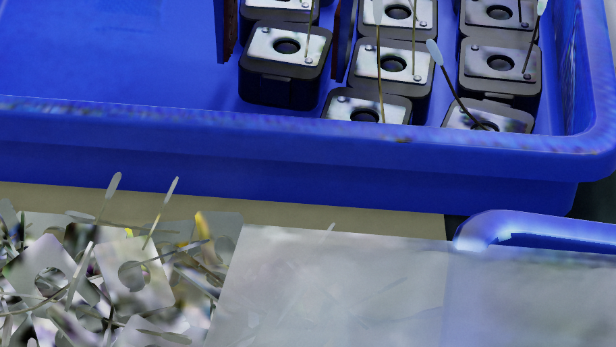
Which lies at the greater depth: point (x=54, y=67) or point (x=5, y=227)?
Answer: Point (x=54, y=67)
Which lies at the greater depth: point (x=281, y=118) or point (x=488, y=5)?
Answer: Point (x=488, y=5)
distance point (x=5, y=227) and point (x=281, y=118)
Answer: Around 139mm
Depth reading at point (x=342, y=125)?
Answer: Around 712mm
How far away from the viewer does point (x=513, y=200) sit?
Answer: Around 744mm
